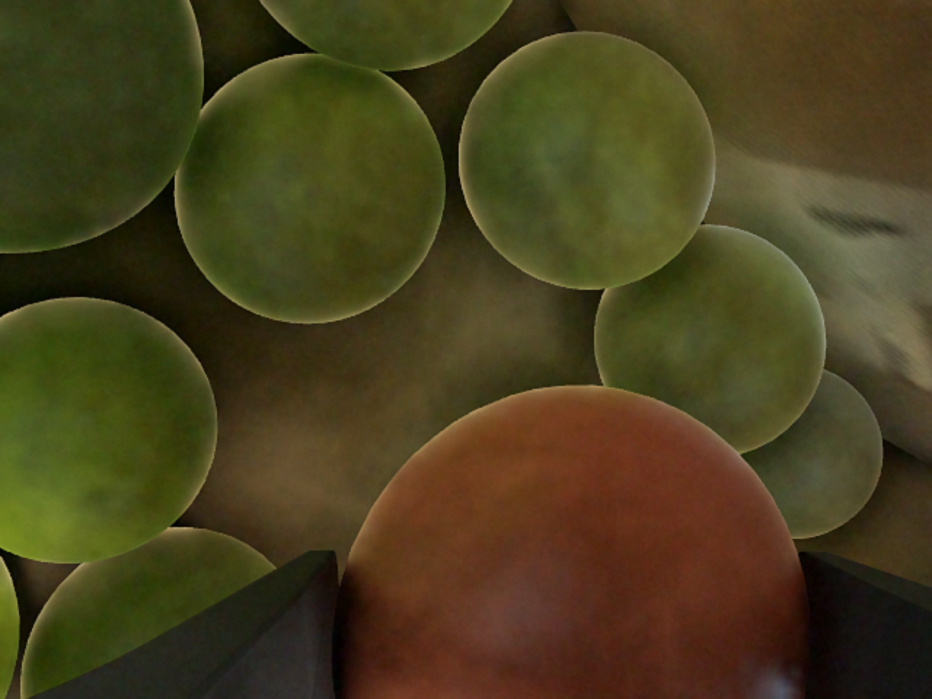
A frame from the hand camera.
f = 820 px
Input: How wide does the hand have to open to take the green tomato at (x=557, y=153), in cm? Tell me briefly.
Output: In reality, the green tomato at (x=557, y=153) is 3 cm wide.
